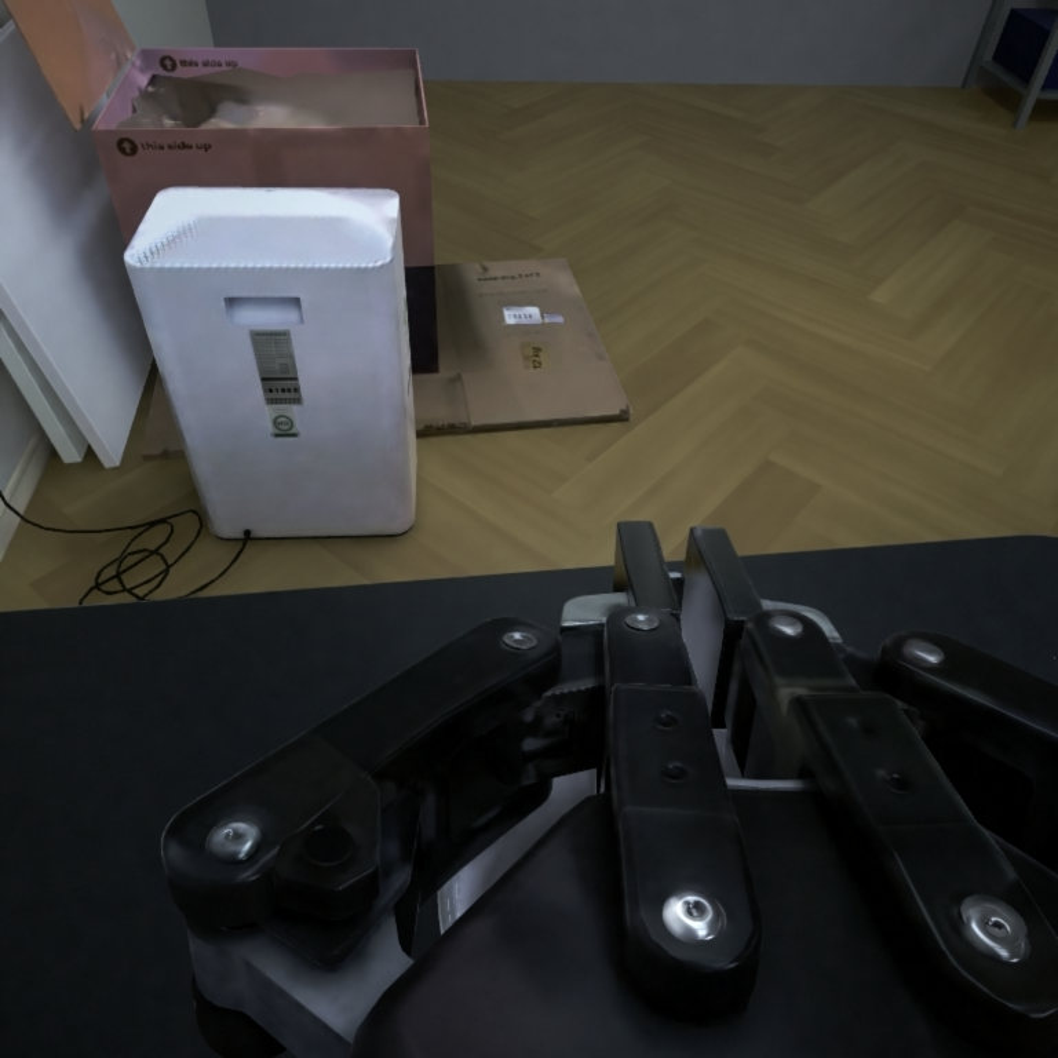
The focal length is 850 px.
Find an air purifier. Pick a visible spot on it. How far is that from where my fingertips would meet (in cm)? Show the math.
Where the fingertips would meet: pixel (661, 572), depth ≈ 17.2 cm
Air purifier: pixel (302, 274), depth ≈ 110.2 cm
Ahead = object depth - fingertip depth = 110.2 - 17.2 = 93.0 cm
Right of the fingertips ≈ -31.9 cm
Down from the fingertips ≈ -33.7 cm
Straight-line distance = √(ahead² + right² + down²) = √(93.0² + (-31.9)² + (-33.7)²) = 103.9 cm
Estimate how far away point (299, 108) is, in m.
1.55
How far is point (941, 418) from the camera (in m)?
1.75
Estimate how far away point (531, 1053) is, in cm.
6.8
